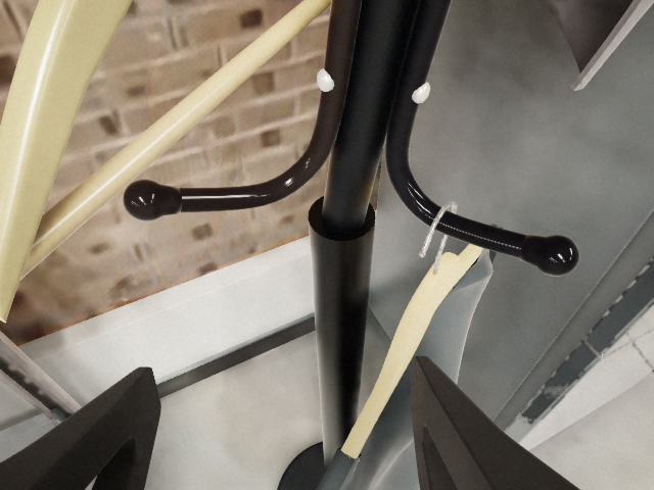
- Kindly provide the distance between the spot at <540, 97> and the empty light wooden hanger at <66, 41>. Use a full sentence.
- The spot at <540, 97> and the empty light wooden hanger at <66, 41> are 564 mm apart.
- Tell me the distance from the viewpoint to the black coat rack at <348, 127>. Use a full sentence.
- The black coat rack at <348, 127> sits 277 mm from the camera.
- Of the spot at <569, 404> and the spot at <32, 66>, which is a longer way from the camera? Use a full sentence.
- Between the spot at <569, 404> and the spot at <32, 66>, the more distant from the lens is the spot at <569, 404>.
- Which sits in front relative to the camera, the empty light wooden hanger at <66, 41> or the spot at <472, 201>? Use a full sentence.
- Looking at the empty light wooden hanger at <66, 41> and the spot at <472, 201>, what sits nearer the lens is the empty light wooden hanger at <66, 41>.
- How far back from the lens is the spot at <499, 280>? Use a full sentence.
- From the lens, the spot at <499, 280> is about 783 mm away.
